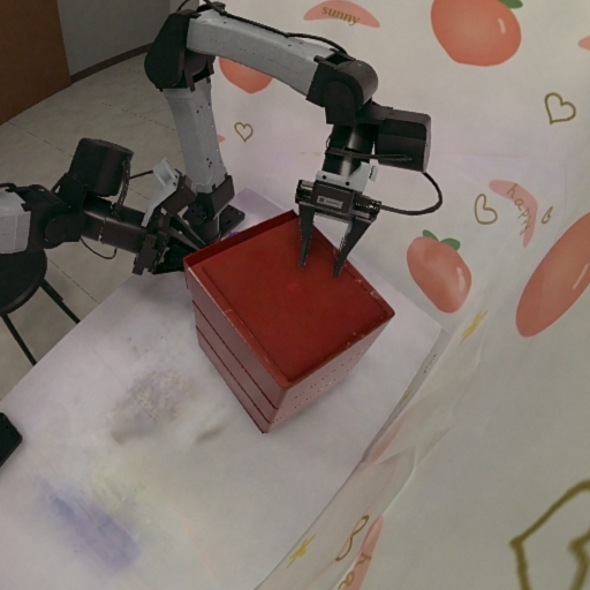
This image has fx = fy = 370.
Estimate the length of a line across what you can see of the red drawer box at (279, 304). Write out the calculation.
True size ≈ 26.4 cm
Edges: (229, 234), (336, 384)
Size in the image = √((336 − 229)² + (384 − 234)²) = 184 px
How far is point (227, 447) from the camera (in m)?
0.55
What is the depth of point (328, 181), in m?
0.35
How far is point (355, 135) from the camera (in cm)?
40.3
